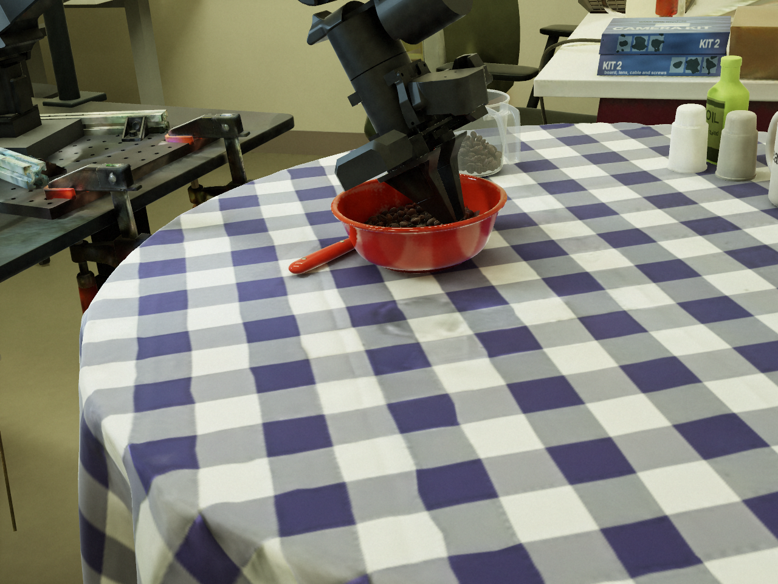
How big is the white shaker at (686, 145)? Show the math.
Physical size ≈ 7.6 cm
Edge pixels: (686, 173), (688, 104)
Size in the image = √((688 - 686)² + (173 - 104)²) = 69 px
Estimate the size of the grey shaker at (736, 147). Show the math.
Physical size ≈ 7.6 cm
Edge pixels: (735, 181), (738, 110)
Size in the image = √((738 - 735)² + (181 - 110)²) = 71 px
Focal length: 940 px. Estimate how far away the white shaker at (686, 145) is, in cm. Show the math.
Distance from the camera = focal length × physical size / size in the image = 940 × 7.6 / 69 = 103.5 cm
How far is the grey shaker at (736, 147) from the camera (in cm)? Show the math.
Distance from the camera = focal length × physical size / size in the image = 940 × 7.6 / 71 = 100.6 cm
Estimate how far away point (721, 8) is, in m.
2.04
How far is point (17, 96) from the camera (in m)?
1.11
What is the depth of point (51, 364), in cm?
231.3
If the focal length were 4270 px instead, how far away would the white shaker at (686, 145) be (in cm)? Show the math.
Distance from the camera = focal length × physical size / size in the image = 4270 × 7.6 / 69 = 470.3 cm
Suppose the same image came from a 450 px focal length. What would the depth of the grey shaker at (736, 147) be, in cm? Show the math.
Distance from the camera = focal length × physical size / size in the image = 450 × 7.6 / 71 = 48.2 cm
